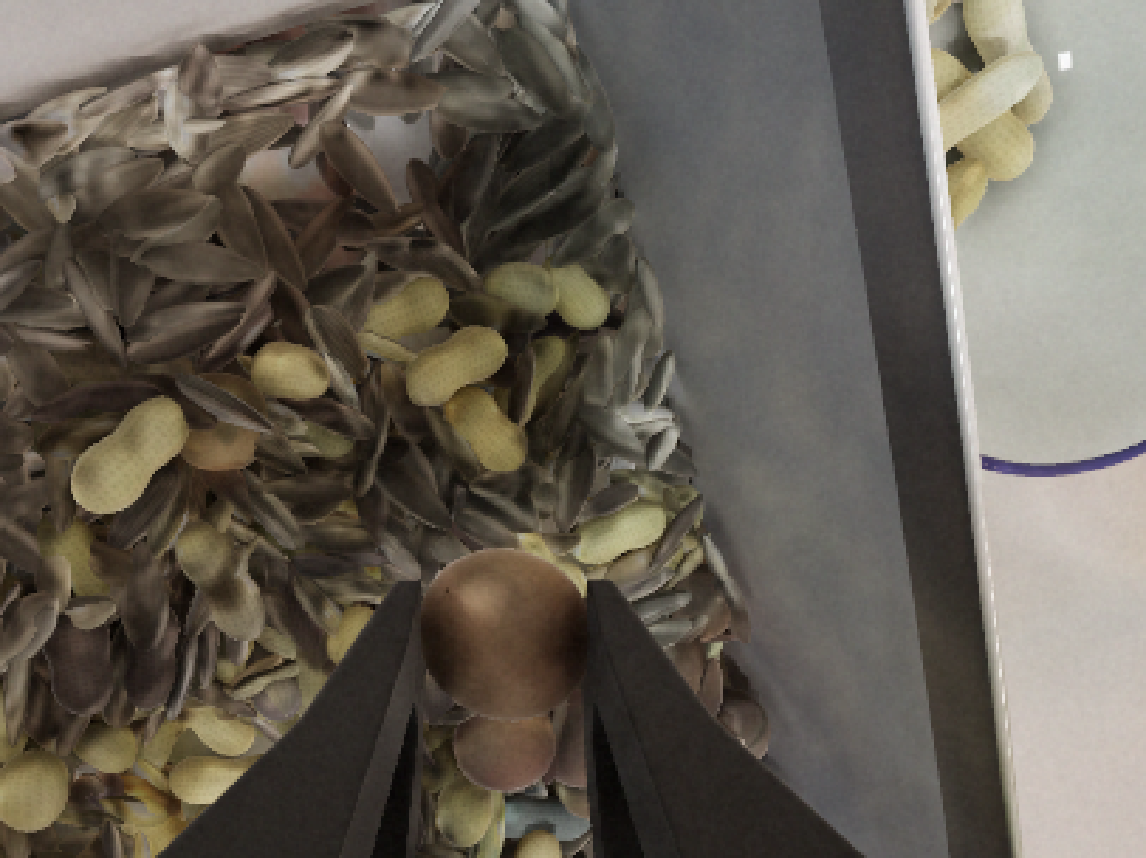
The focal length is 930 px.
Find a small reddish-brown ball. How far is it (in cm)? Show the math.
Location: (506, 639)
Edges: (505, 548), (505, 718)
Span in the image = 718 - 548 = 170 px
Physical span ≈ 2.0 cm
Distance = focal length * physical span / span in the image = 930 * 2.0 / 170 = 10.9 cm
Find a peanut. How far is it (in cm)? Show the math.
Location: (100, 484)
Edges: (81, 505), (180, 406)
Span in the image = sqrt((180 - 81)^2 + (505 - 406)^2) = 140 px
Physical span ≈ 2.5 cm
Distance = focal length * physical span / span in the image = 930 * 2.5 / 140 = 16.6 cm
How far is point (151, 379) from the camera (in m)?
0.178
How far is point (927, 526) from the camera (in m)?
0.149
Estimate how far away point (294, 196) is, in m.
0.190
